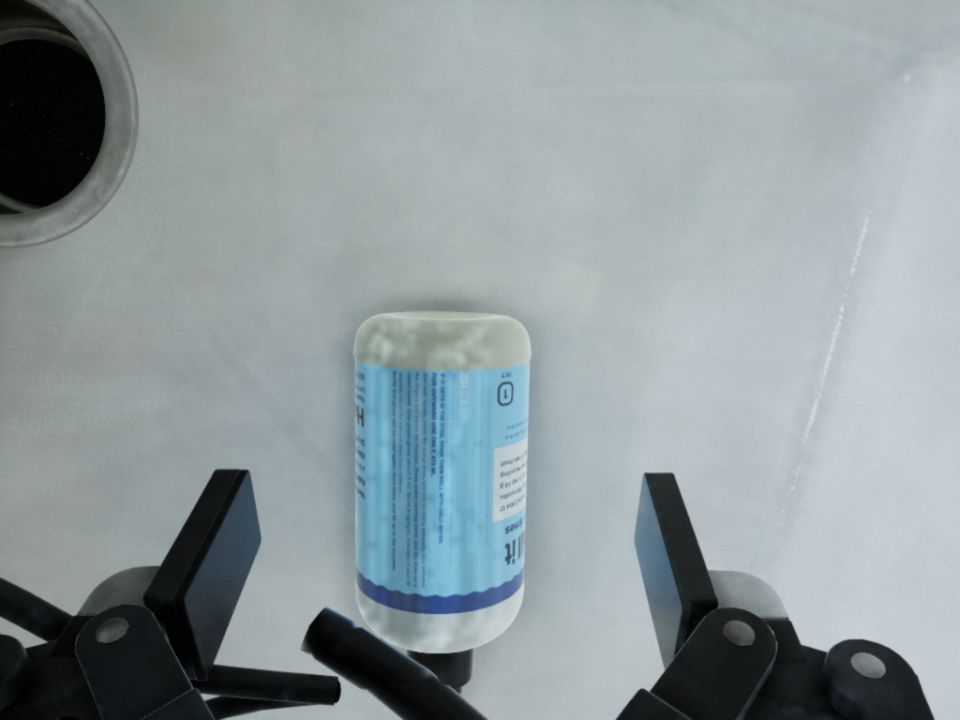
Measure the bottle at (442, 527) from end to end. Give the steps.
Physical span ~ 12.1 cm
Endpoints: (442, 312), (442, 653)
Apparent span = 653 - 312 = 341 px
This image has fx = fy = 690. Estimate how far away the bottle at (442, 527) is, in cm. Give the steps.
Depth = focal length * physical span / apparent span = 690 * 12.1 / 341 = 24.5 cm
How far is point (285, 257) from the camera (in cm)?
28.7
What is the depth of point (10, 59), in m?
0.310
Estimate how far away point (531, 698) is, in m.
0.320
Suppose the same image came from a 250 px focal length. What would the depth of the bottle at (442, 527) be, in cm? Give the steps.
Depth = focal length * physical span / apparent span = 250 * 12.1 / 341 = 8.9 cm
